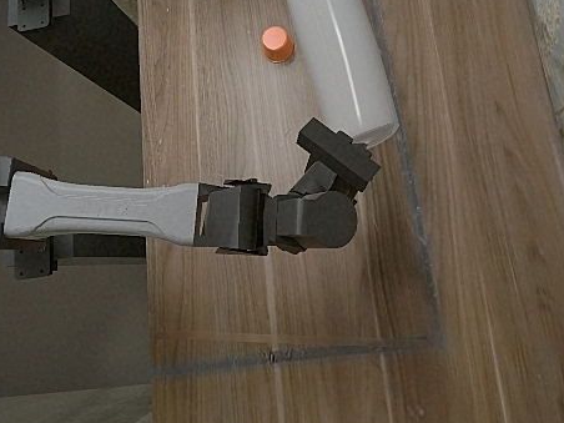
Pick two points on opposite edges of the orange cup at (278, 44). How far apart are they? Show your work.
Actual span ≈ 6.6 cm
Opposite edges: (278, 26), (278, 63)
Span in the image = 63 - 26 = 37 px
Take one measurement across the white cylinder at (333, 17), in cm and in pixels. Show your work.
Actual span ≈ 10.7 cm
Opposite edges: (295, 29), (364, 8)
Span in the image = sqrt((364 - 295)^2 + (29 - 8)^2) = 72 px
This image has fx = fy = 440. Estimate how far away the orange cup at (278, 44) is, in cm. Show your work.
Distance from the camera = focal length * actual span / span in the image = 440 * 6.6 / 37 = 78.5 cm
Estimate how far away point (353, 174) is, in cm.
44.7
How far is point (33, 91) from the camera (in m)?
1.901
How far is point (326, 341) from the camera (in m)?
0.714
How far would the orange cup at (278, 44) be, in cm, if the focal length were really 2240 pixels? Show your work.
Distance from the camera = focal length * actual span / span in the image = 2240 * 6.6 / 37 = 399.6 cm
